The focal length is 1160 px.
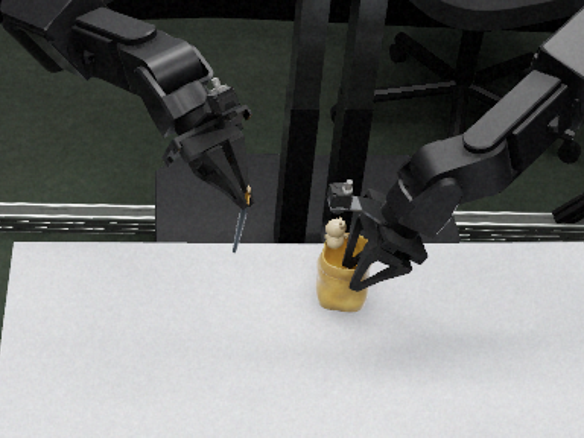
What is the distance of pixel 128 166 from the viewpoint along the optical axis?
281.0 cm

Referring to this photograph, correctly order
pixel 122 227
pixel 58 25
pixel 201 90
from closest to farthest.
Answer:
1. pixel 201 90
2. pixel 58 25
3. pixel 122 227

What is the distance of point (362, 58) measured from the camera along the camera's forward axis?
1941mm

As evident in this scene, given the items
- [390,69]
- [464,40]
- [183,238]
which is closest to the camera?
[183,238]

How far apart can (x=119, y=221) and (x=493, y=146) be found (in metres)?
1.401

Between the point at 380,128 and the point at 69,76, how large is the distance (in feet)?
2.773

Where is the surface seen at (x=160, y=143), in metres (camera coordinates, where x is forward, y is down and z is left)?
(2.891, -0.189, 0.330)

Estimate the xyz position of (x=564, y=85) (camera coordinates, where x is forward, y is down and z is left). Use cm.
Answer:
(138.5, -15.9, -32.6)

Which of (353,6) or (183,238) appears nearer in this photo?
(353,6)

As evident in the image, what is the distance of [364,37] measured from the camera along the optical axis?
191.5 cm

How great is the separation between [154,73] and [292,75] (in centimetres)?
72.0

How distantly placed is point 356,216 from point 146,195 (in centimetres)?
137.0

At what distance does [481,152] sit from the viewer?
1.335m

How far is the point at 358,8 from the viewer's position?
1.891 meters

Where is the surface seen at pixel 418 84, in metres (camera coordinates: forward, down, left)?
(2.974, -0.346, -0.326)

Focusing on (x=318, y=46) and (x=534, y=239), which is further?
(x=534, y=239)

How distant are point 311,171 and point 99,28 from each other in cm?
75.8

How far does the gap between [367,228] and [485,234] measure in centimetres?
133.6

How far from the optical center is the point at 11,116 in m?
2.930

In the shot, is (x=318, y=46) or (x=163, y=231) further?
(x=163, y=231)

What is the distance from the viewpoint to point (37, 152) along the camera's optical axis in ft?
9.260

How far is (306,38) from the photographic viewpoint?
6.253 ft

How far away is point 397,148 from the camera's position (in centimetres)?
295.6
